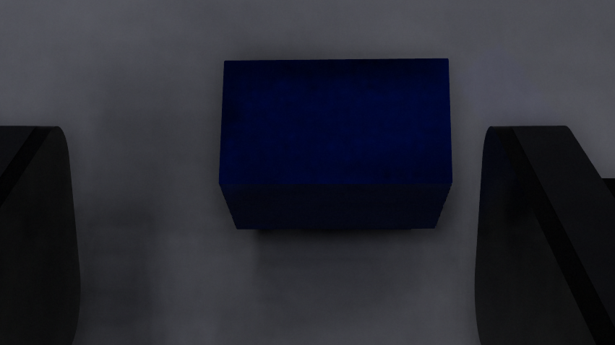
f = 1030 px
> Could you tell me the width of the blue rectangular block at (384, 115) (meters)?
About 0.02 m.
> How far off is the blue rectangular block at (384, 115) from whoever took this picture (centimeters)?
About 9 cm.
